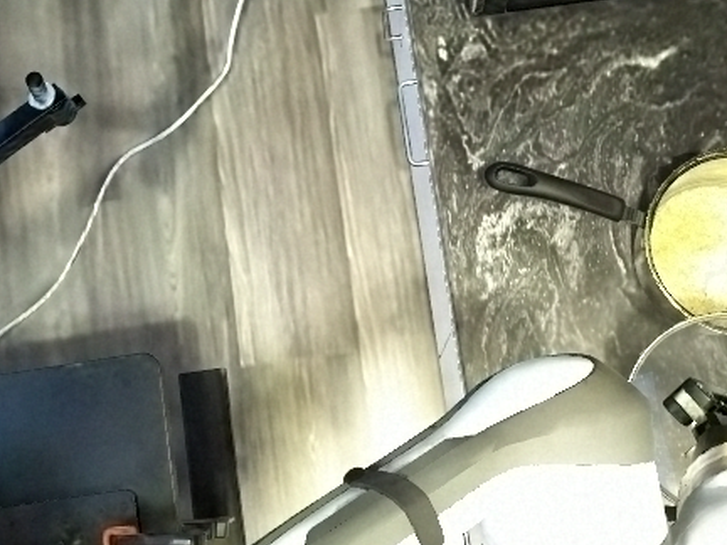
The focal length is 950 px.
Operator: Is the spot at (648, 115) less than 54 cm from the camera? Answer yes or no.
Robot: no
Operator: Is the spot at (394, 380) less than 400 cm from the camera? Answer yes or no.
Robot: yes
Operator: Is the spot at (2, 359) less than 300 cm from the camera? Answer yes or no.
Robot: yes
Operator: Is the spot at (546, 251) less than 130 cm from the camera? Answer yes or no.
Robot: yes
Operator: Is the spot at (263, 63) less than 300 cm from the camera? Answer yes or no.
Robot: yes
